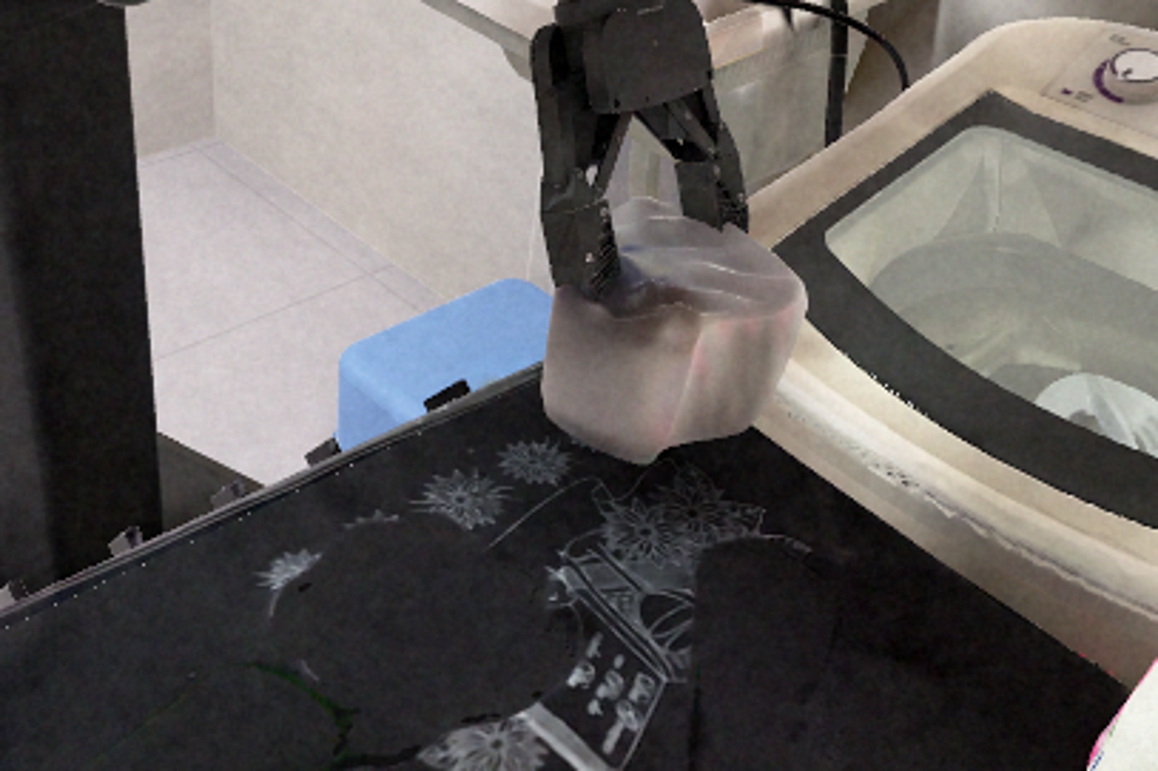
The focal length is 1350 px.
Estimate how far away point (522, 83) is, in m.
2.073
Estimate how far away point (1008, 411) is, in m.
0.919
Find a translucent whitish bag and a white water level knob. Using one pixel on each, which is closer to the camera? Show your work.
Translucent whitish bag: at (738, 322), depth ~ 67.1 cm
White water level knob: at (1125, 75), depth ~ 119.5 cm
Comparison: 67.1 < 119.5
Closer to the camera: translucent whitish bag
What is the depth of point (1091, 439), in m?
0.896
